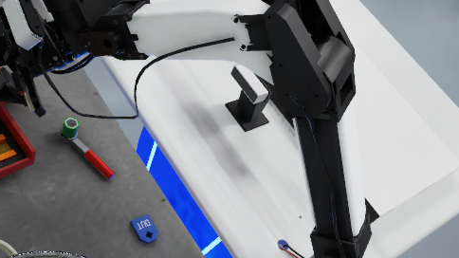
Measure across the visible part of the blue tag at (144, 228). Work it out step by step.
Actual size ≈ 4.0 cm
Edge pixels: (138, 218), (152, 241)
Size in pixels = √((152 - 138)² + (241 - 218)²) = 27 px
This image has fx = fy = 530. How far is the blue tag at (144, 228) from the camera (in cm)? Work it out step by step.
Depth = focal length · actual size / size in pixels = 530 · 4.0 / 27 = 78.5 cm
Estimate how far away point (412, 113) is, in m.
1.077
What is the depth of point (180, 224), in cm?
80.1
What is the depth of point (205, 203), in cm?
83.3
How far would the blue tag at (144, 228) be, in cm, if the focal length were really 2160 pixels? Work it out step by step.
Depth = focal length · actual size / size in pixels = 2160 · 4.0 / 27 = 320.0 cm
